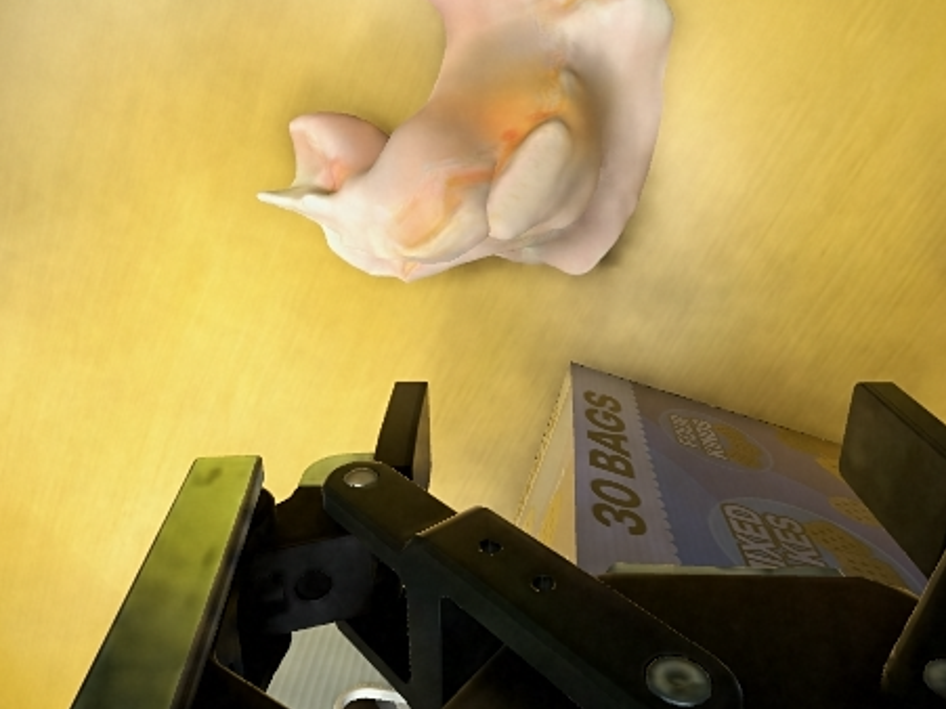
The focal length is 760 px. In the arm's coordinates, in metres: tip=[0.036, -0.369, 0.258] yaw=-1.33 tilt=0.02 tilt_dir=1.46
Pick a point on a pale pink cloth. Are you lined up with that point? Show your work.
Pale pink cloth: pixel (468, 187)
Going straight down, the gripper lands at: (560, 213)
Error right in the picture ≈ -0.043 m
Error up in the picture ≈ 0.018 m
Picture right, in the arm's axes = (cos(yaw), sin(yaw)) = (cos(-1.33), sin(-1.33)) = (0.238, -0.971)
Picture up, in the arm's axes = (-sin(yaw), cos(yaw)) = (0.971, 0.238)
Move = error right × picture right + error up × picture up = -0.043 × (0.238, -0.971) + 0.018 × (0.971, 0.238) = (0.007, 0.046) m
Target = tip + move = (0.036, -0.369) + (0.007, 0.046) = (0.043, -0.323) m
Length of the move = √(0.007² + 0.046²) = 0.047 m
Lined up (within 0.02 m)? 0.047 ≥ 0.02, so no
